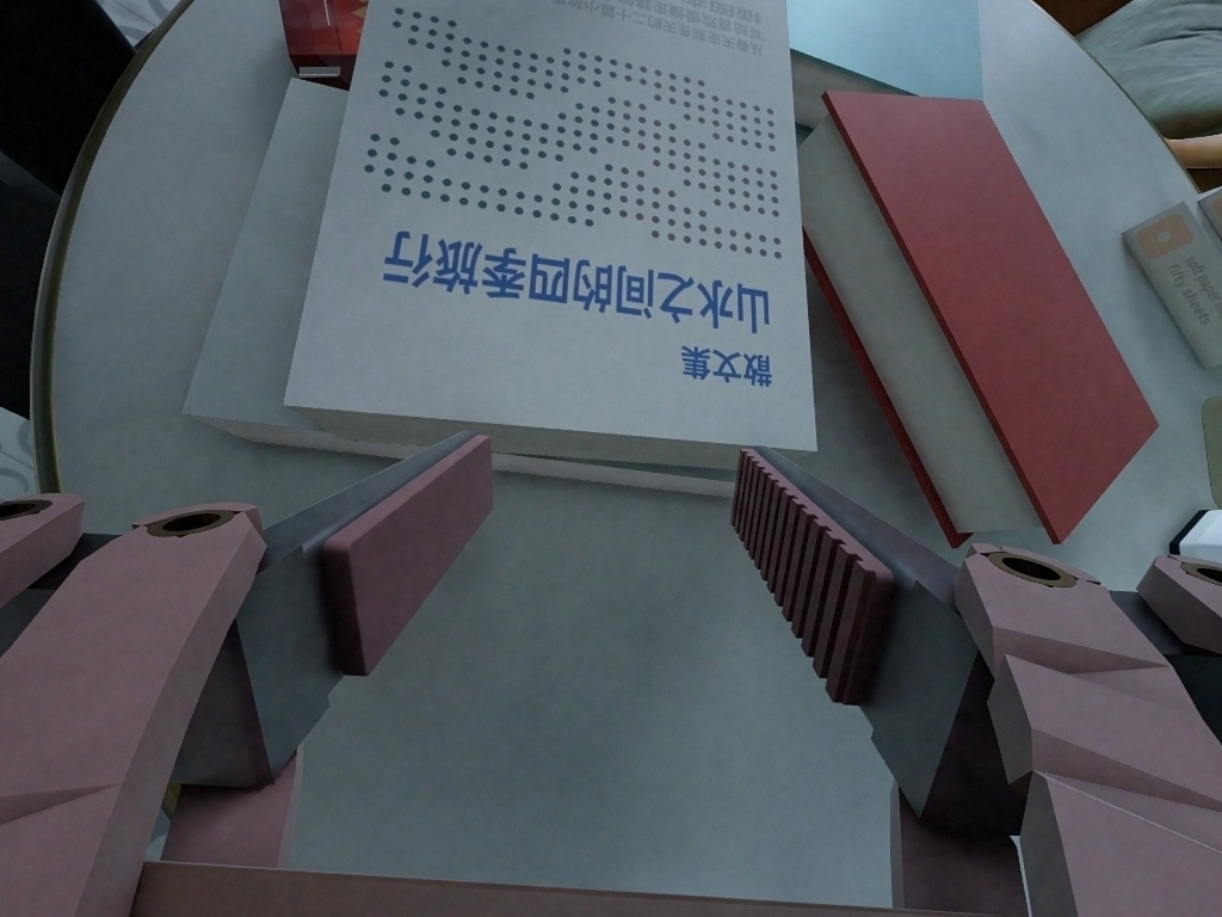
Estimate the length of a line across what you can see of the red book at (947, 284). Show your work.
Physical size ≈ 21.4 cm
Edge pixels: (845, 92), (1076, 525)
Size in the image = sqrt((1076 - 845)^2 + (525 - 92)^2) = 491 px
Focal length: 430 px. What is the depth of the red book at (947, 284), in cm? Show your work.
Depth = focal length * physical size / size in the image = 430 * 21.4 / 491 = 18.7 cm
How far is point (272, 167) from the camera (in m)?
0.176
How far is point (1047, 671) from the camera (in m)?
0.027
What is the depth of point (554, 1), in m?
0.168
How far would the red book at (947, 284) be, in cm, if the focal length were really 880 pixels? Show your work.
Depth = focal length * physical size / size in the image = 880 * 21.4 / 491 = 38.4 cm
